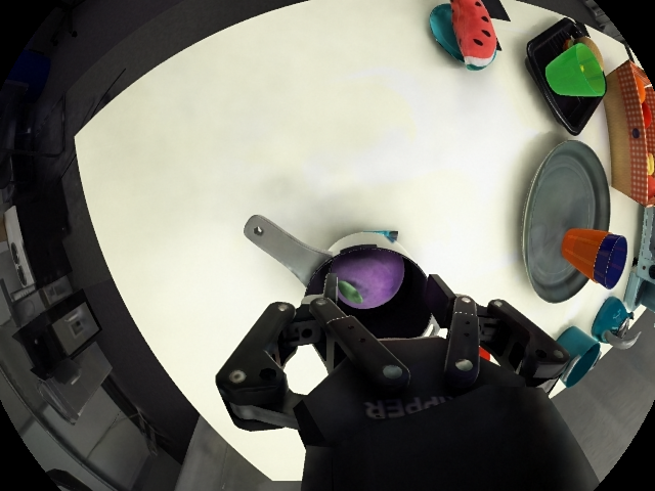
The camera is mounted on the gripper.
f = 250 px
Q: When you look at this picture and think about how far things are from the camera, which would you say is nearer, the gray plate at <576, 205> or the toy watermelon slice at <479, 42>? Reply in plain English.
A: In the comparison between the gray plate at <576, 205> and the toy watermelon slice at <479, 42>, the closer to the camera is the toy watermelon slice.
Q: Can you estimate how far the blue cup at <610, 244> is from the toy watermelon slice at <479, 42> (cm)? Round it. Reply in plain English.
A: The segment joining the toy watermelon slice at <479, 42> and the blue cup at <610, 244> has a length of 30 centimeters.
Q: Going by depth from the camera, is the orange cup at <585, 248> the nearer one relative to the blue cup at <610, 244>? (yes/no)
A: No
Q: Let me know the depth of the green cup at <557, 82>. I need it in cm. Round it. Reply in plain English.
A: As far as I can tell, the green cup at <557, 82> is 19 centimeters from the camera.
